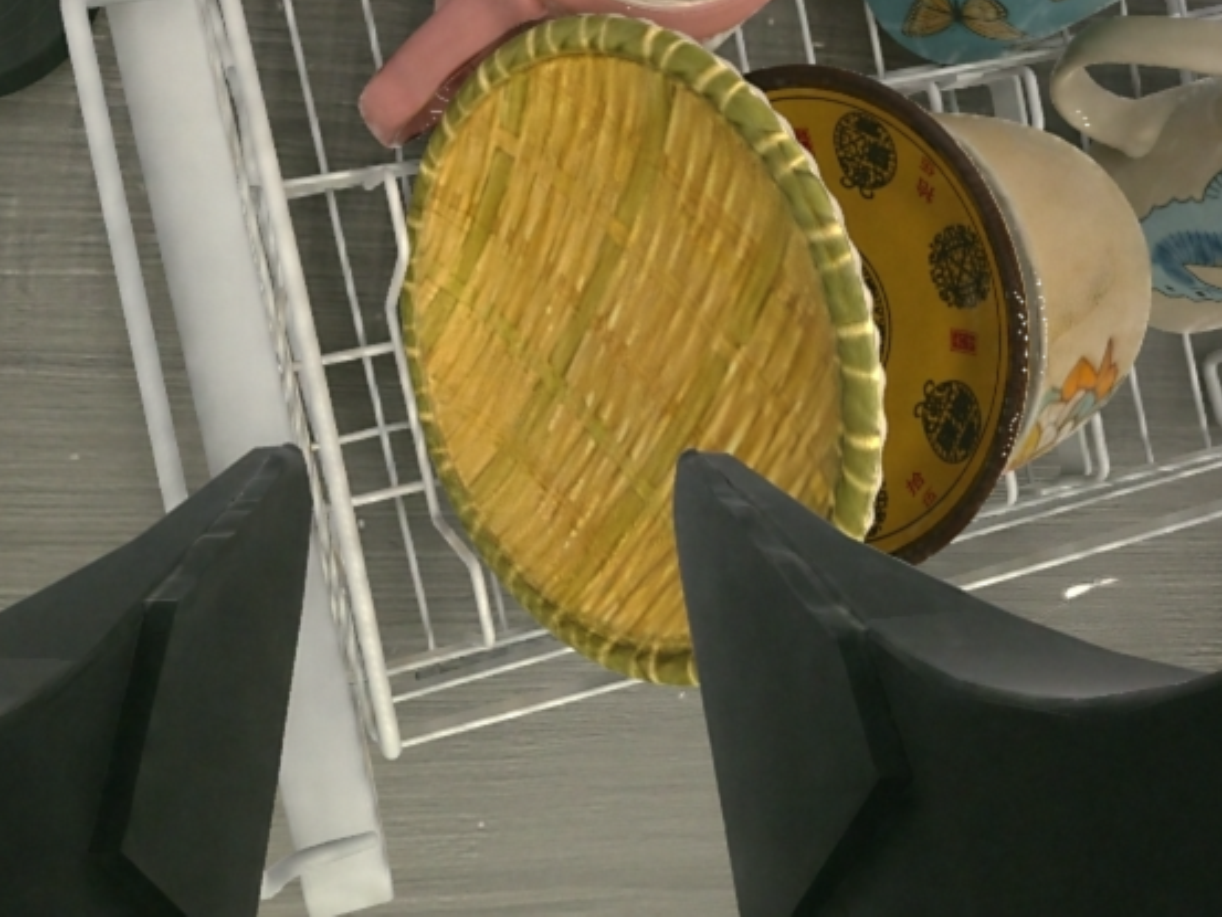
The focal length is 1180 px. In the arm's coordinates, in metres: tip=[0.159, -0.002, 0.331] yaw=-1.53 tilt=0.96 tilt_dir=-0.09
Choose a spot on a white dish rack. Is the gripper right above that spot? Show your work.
White dish rack: pixel (253, 396)
Spot straight below the gripper: (348, 438)
Error right in the picture ≈ -0.029 m
Error up in the picture ≈ 0.007 m
Picture right, in the arm's axes = (cos(yaw), sin(yaw)) = (cos(-1.53), sin(-1.53)) = (0.041, -0.999)
Picture up, in the arm's axes = (-sin(yaw), cos(yaw)) = (0.999, 0.041)
Move = error right · picture right + error up · picture up = -0.029 · (0.041, -0.999) + 0.007 · (0.999, 0.041) = (0.006, 0.029) m
Goal = tip + move = (0.159, -0.002) + (0.006, 0.029) = (0.165, 0.027) m
Distance to move = √(0.006² + 0.029²) = 0.030 m
Lined up (within 0.02 m)? 0.030 ≥ 0.02, so no
